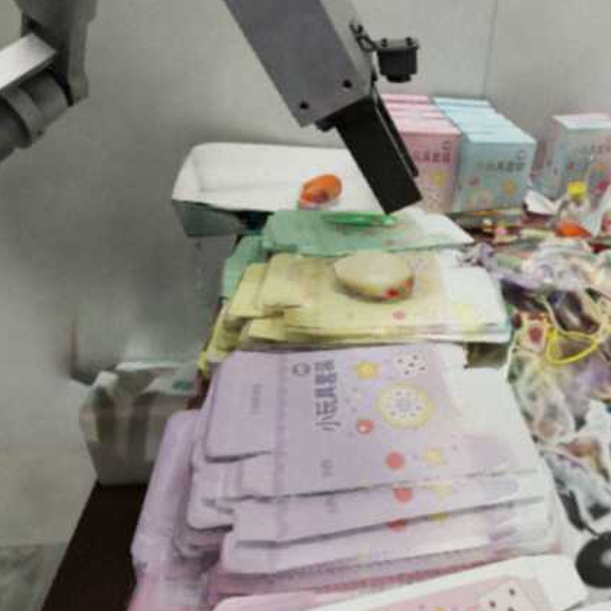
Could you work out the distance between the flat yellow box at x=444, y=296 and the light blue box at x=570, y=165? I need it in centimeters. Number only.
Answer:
30.4
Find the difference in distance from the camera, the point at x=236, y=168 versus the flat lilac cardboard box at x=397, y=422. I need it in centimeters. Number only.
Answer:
33.1
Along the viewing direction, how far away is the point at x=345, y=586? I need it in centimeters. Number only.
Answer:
22.2
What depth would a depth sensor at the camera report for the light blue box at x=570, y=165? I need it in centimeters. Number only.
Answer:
51.4
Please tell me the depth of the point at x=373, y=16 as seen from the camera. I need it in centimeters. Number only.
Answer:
51.8
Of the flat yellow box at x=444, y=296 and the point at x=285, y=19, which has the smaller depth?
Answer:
point at x=285, y=19
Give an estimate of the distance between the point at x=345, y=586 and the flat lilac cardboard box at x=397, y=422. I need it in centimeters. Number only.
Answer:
6.8
